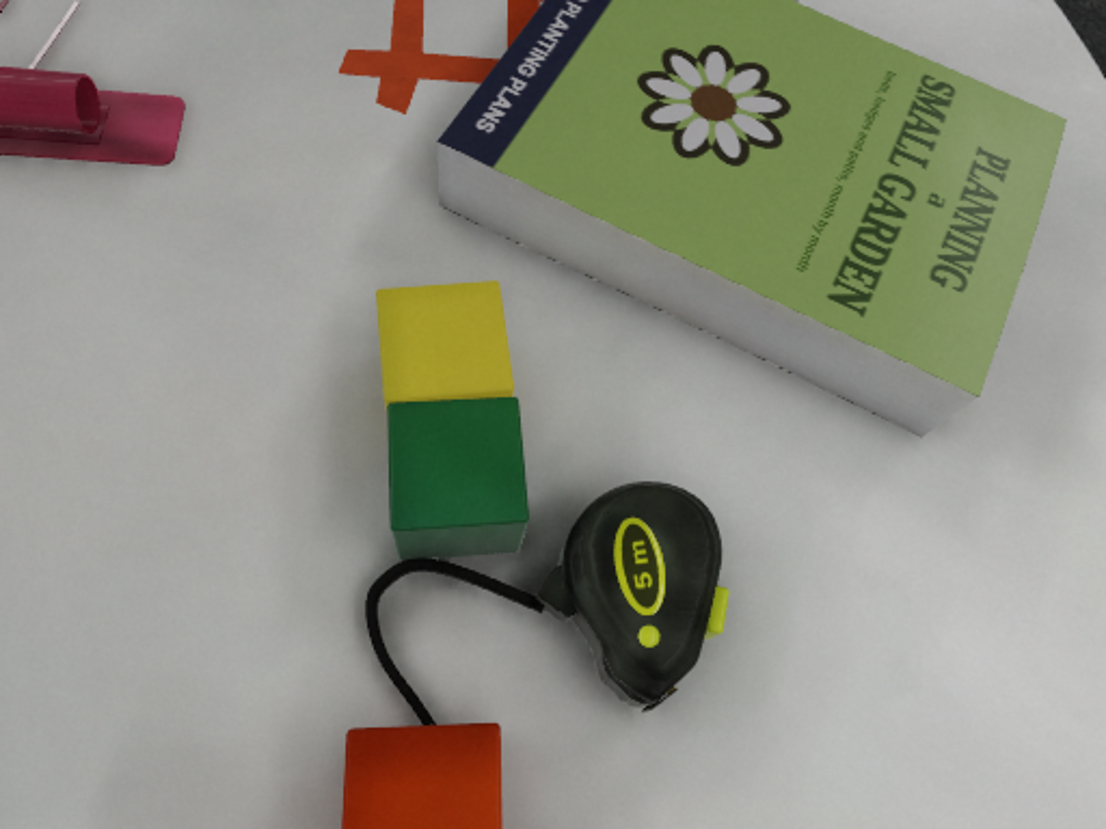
Of the black tape measure @ (625, 555) and the orange-red flat lattice @ (394, 74), which one is farther from the camera?
Answer:
The orange-red flat lattice
Judging by the image, how wide do you think the green cube @ (459, 441) is?
Answer:
0.049 meters
What distance is the magenta long holder @ (48, 109) from the camera at?
Answer:
0.381 meters
